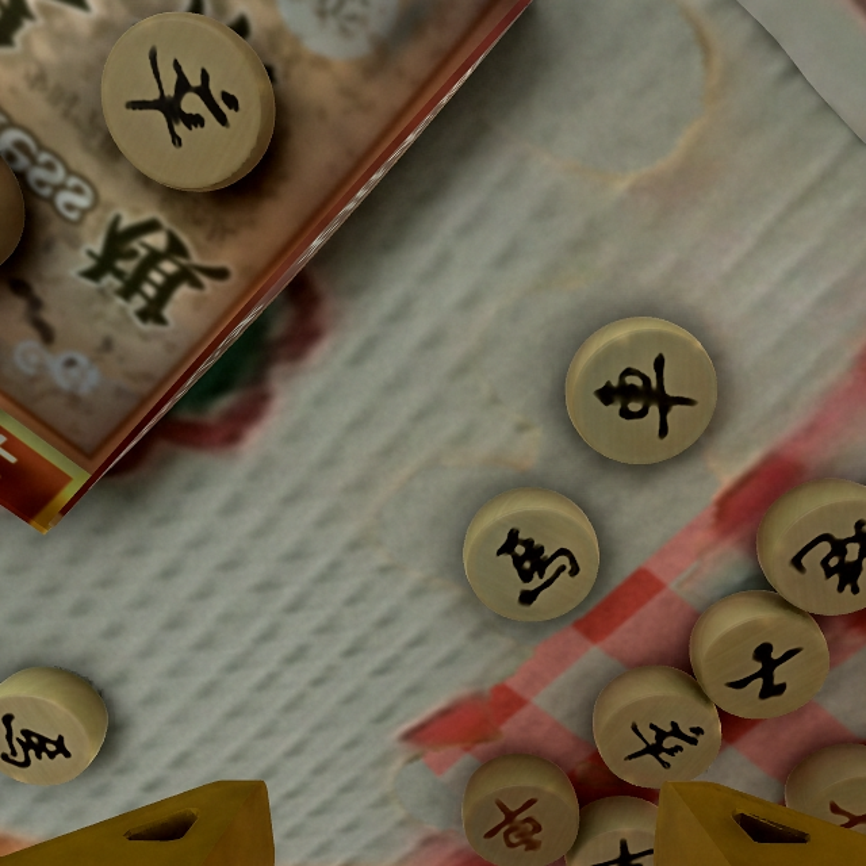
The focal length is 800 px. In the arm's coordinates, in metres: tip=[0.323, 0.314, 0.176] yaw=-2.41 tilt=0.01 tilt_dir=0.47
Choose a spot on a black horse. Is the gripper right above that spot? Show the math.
Black horse: pixel (510, 540)
Where the gripper would land: (463, 508)
Error right in the picture ≈ 0.009 m
Error up in the picture ≈ -0.002 m
Picture right, in the arm's axes = (cos(yaw), sin(yaw)) = (cos(-2.41), sin(-2.41)) = (-0.744, -0.668)
Picture up, in the arm's axes = (-sin(yaw), cos(yaw)) = (0.668, -0.744)
Move = error right × picture right + error up × picture up = 0.009 × (-0.744, -0.668) + (-0.002) × (0.668, -0.744) = (-0.008, -0.005) m
Target = tip + move = (0.323, 0.314) + (-0.008, -0.005) = (0.315, 0.309) m
Distance to move = √((-0.008)² + (-0.005)²) = 0.009 m
Lined up (within 0.02 m)? 0.009 < 0.02, so yes
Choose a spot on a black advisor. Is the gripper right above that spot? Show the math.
Black advisor: pixel (769, 635)
Where the gripper would land: (463, 508)
Error right in the picture ≈ 0.061 m
Error up in the picture ≈ -0.022 m
Picture right, in the arm's axes = (cos(yaw), sin(yaw)) = (cos(-2.41), sin(-2.41)) = (-0.744, -0.668)
Picture up, in the arm's axes = (-sin(yaw), cos(yaw)) = (0.668, -0.744)
Move = error right × picture right + error up × picture up = 0.061 × (-0.744, -0.668) + (-0.022) × (0.668, -0.744) = (-0.060, -0.024) m
Target = tip + move = (0.323, 0.314) + (-0.060, -0.024) = (0.263, 0.290) m
Distance to move = √((-0.060)² + (-0.024)²) = 0.065 m
Lined up (within 0.02 m)? 0.065 ≥ 0.02, so no
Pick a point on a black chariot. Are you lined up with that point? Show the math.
Black chariot: pixel (629, 363)
Where the gripper would land: (463, 508)
Error right in the picture ≈ 0.029 m
Error up in the picture ≈ 0.033 m
Picture right, in the arm's axes = (cos(yaw), sin(yaw)) = (cos(-2.41), sin(-2.41)) = (-0.744, -0.668)
Picture up, in the arm's axes = (-sin(yaw), cos(yaw)) = (0.668, -0.744)
Move = error right × picture right + error up × picture up = 0.029 × (-0.744, -0.668) + 0.033 × (0.668, -0.744) = (0.000, -0.044) m
Target = tip + move = (0.323, 0.314) + (0.000, -0.044) = (0.323, 0.270) m
Distance to move = √(0.000² + (-0.044)²) = 0.044 m
Lined up (within 0.02 m)? 0.044 ≥ 0.02, so no
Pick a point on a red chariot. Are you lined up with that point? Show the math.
Red chariot: pixel (509, 803)
Where the gripper would land: (463, 508)
Error right in the picture ≈ 0.010 m
Error up in the picture ≈ -0.067 m
Picture right, in the arm's axes = (cos(yaw), sin(yaw)) = (cos(-2.41), sin(-2.41)) = (-0.744, -0.668)
Picture up, in the arm's axes = (-sin(yaw), cos(yaw)) = (0.668, -0.744)
Move = error right × picture right + error up × picture up = 0.010 × (-0.744, -0.668) + (-0.067) × (0.668, -0.744) = (-0.052, 0.043) m
Target = tip + move = (0.323, 0.314) + (-0.052, 0.043) = (0.271, 0.357) m
Distance to move = √((-0.052)² + 0.043²) = 0.067 m
Lined up (within 0.02 m)? 0.067 ≥ 0.02, so no
